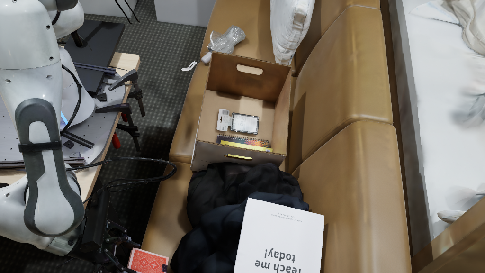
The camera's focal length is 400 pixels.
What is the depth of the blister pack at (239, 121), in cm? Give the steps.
Physical size ≈ 17.1 cm
Edge pixels: (217, 119), (258, 124)
Size in pixels = √((258 - 217)² + (124 - 119)²) = 41 px
Distance = focal length · physical size / size in pixels = 400 · 17.1 / 41 = 166.8 cm
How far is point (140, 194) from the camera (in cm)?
200.6
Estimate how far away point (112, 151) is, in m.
2.148
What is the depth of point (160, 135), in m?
2.223
